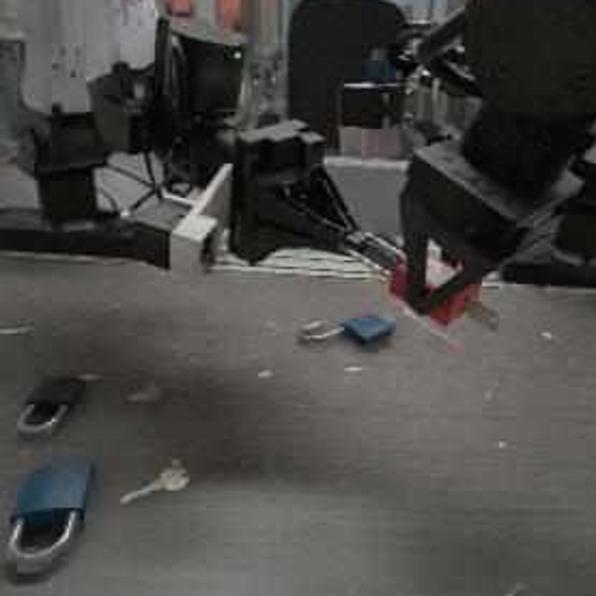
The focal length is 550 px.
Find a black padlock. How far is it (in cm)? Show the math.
Location: (54, 401)
Opposite edges: (27, 432), (72, 376)
Size in the image = sqrt((72 - 27)**2 + (432 - 376)**2) = 72 px
Physical size ~ 5.2 cm
Depth = focal length * physical size / size in the image = 550 * 5.2 / 72 = 39.7 cm
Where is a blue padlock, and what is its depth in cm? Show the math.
Location: (50, 498)
Opposite edges: (27, 565), (68, 462)
Size in the image = sqrt((68 - 27)**2 + (565 - 462)**2) = 111 px
Physical size ~ 6.1 cm
Depth = focal length * physical size / size in the image = 550 * 6.1 / 111 = 30.2 cm
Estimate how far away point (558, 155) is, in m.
0.271
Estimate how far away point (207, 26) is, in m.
0.431
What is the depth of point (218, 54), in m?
0.403
